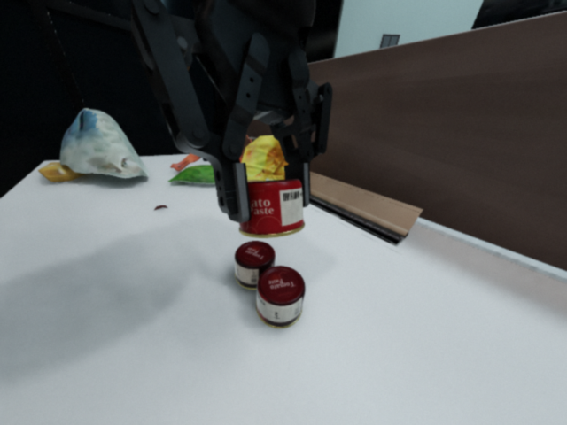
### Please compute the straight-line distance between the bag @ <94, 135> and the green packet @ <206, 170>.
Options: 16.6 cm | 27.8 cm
27.8 cm

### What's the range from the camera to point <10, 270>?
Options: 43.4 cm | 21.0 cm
21.0 cm

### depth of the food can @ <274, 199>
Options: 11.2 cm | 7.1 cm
11.2 cm

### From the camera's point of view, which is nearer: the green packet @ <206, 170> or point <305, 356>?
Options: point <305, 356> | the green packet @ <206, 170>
point <305, 356>

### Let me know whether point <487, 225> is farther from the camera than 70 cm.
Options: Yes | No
No

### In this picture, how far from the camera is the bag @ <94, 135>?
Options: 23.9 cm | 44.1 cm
44.1 cm

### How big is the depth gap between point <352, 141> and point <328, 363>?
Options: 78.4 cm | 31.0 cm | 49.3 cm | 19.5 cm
31.0 cm

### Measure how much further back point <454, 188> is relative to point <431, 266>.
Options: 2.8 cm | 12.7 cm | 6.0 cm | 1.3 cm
6.0 cm

